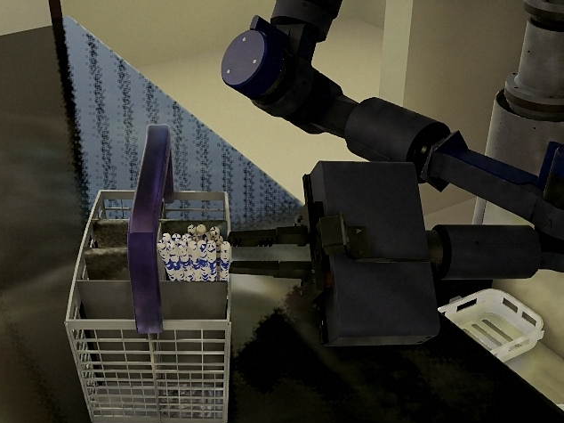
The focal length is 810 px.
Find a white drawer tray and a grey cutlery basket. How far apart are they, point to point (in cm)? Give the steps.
White drawer tray: pixel (527, 337), depth ≈ 107.6 cm
Grey cutlery basket: pixel (169, 348), depth ≈ 75.3 cm
Difference across the image ≈ 45.3 cm
Depth difference = 107.6 - 75.3 = 32.3 cm
Distance = √(difference across the image² + depth difference²) = √(45.3² + 32.3²) = 55.6 cm
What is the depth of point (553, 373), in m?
1.077
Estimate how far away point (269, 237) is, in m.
0.653
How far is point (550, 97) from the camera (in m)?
1.318
